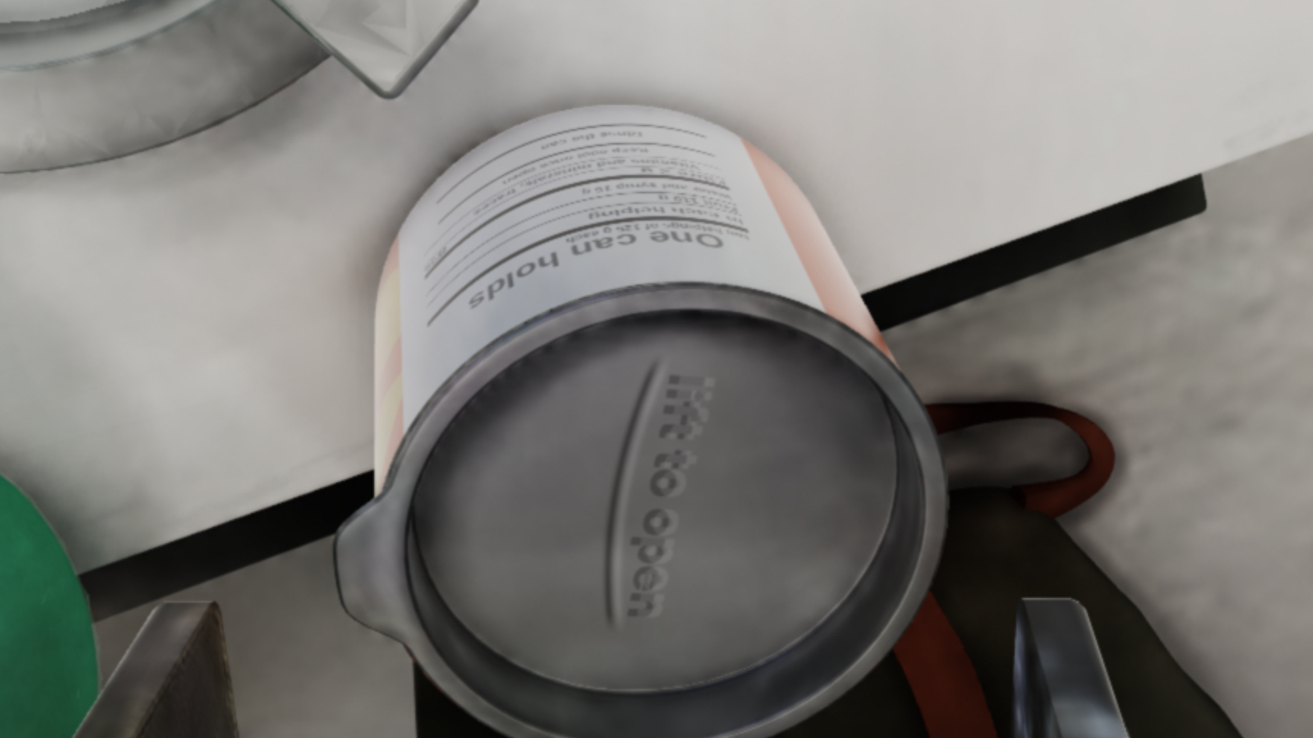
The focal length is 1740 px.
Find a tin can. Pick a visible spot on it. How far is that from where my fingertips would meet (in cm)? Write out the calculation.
Where the fingertips would meet: at (638, 622), depth ~ 20.3 cm
Tin can: at (437, 295), depth ~ 20.1 cm
Forward = object depth - fingertip depth = 20.1 - 20.3 = -0.2 cm
Right of the fingertips ~ -2.3 cm
Down from the fingertips ~ -3.8 cm
Distance = sqrt(forward**2 + right**2 + down**2) = sqrt((-0.2)**2 + (-2.3)**2 + (-3.8)**2) = 4.4 cm
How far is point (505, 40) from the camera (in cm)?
22.4
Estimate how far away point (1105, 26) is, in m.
0.237
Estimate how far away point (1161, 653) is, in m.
0.842
